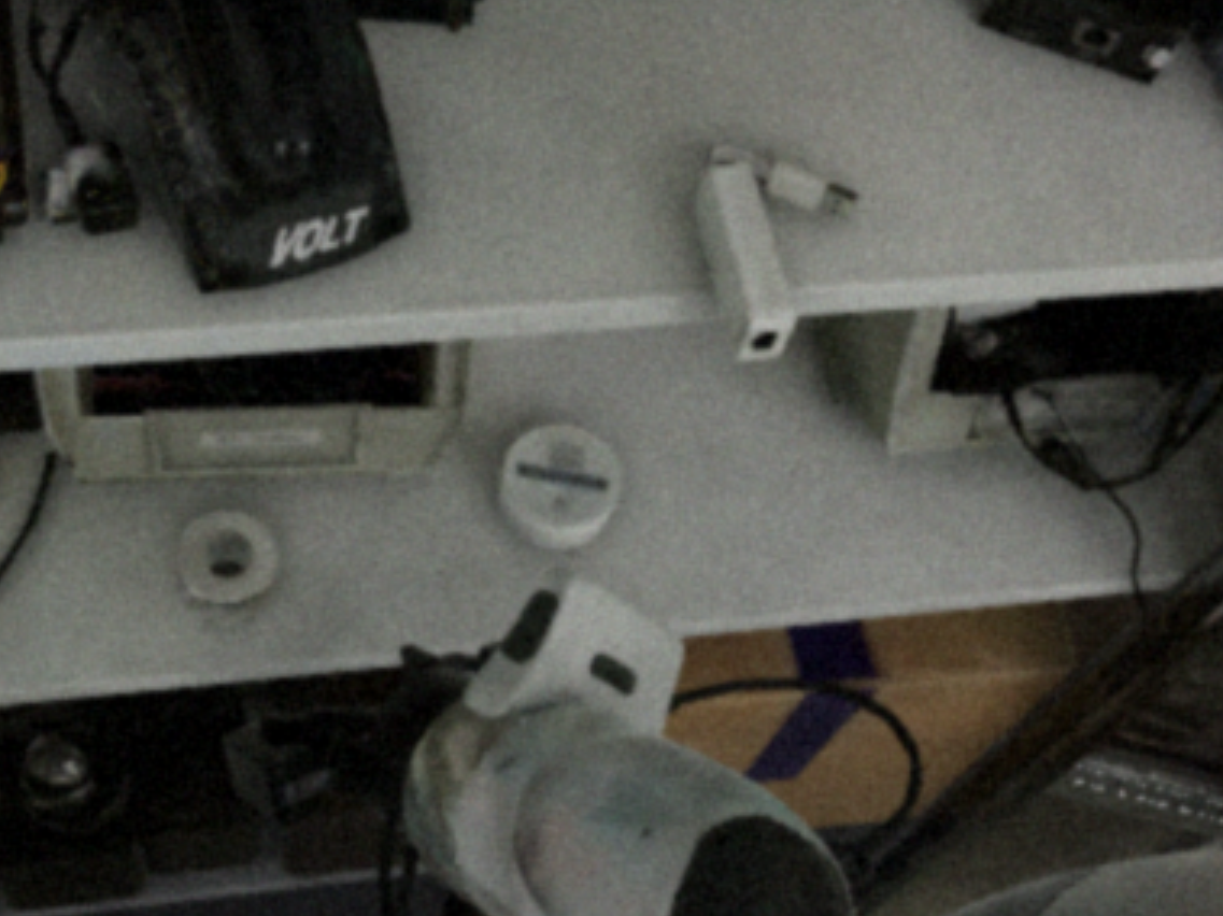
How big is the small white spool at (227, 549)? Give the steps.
True span ≈ 6.0 cm
Edge pixels: (227, 509), (227, 624)
Span in the image = 624 − 509 = 115 px
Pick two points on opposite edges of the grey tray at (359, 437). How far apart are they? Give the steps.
True span ≈ 20.7 cm
Edge pixels: (48, 433), (467, 404)
Span in the image = √((467 − 48)² + (433 − 404)²) = 420 px
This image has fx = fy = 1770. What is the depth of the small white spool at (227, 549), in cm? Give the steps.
Depth = focal length × true span ÷ span in the image = 1770 × 6.0 ÷ 115 = 92.3 cm
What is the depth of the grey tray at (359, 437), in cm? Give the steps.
Depth = focal length × true span ÷ span in the image = 1770 × 20.7 ÷ 420 = 87.2 cm
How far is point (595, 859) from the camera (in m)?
0.56
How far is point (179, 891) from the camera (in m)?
1.29
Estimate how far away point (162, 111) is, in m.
0.59
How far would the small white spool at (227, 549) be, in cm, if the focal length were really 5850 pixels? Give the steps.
Depth = focal length × true span ÷ span in the image = 5850 × 6.0 ÷ 115 = 305.2 cm
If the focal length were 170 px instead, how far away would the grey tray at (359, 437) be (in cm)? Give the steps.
Depth = focal length × true span ÷ span in the image = 170 × 20.7 ÷ 420 = 8.4 cm
